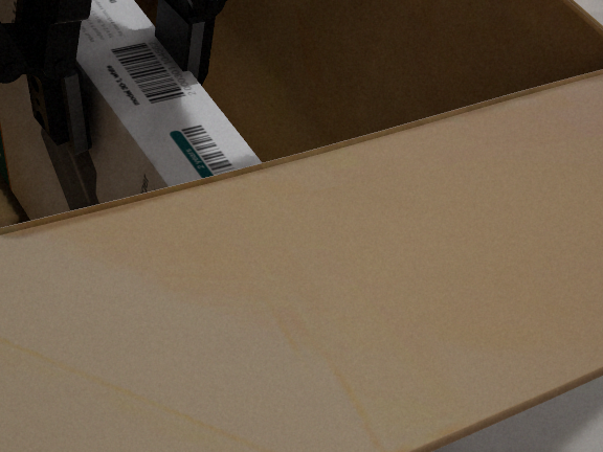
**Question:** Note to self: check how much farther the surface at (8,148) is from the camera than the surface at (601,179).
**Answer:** The range offset of the surface at (8,148) beyond the surface at (601,179) is 19cm.

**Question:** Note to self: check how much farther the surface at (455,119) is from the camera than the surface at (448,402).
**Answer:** The range offset of the surface at (455,119) beyond the surface at (448,402) is 14cm.

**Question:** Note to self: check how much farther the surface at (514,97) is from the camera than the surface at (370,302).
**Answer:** The range offset of the surface at (514,97) beyond the surface at (370,302) is 13cm.

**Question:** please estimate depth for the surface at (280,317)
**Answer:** The surface at (280,317) appears at a camera distance of 35cm.

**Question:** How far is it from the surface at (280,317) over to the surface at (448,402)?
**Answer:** Between the surface at (280,317) and the surface at (448,402), the distance is 5cm.

